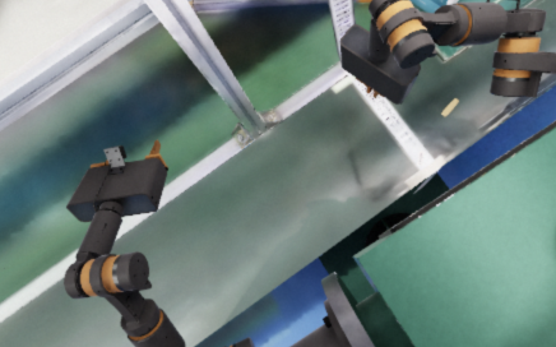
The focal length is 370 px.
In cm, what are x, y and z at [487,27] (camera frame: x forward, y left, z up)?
(52.0, -31.1, 21.5)

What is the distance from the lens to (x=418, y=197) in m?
1.216

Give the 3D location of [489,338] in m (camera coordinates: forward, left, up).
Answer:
(0.244, -0.148, -0.115)

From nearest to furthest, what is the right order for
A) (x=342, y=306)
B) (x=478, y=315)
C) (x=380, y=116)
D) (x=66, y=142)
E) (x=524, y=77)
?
(x=478, y=315)
(x=342, y=306)
(x=524, y=77)
(x=380, y=116)
(x=66, y=142)

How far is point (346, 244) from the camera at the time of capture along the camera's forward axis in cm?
122.8

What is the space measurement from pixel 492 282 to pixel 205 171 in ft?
2.213

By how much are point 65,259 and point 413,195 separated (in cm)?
101.2

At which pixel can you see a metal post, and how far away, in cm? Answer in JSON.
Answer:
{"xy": [182, 28], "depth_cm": 45.1}

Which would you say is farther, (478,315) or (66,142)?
(66,142)

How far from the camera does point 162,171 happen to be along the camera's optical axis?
2.208 feet

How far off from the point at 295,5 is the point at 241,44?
16.2 centimetres

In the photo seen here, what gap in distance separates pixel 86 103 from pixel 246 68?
0.410 meters

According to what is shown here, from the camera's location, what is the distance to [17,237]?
0.901m

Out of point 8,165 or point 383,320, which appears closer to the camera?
point 383,320

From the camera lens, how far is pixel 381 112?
802mm

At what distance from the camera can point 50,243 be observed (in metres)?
0.883

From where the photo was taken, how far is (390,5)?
461 mm

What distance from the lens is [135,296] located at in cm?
56.4

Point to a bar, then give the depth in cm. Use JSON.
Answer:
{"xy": [209, 5], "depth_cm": 92.5}
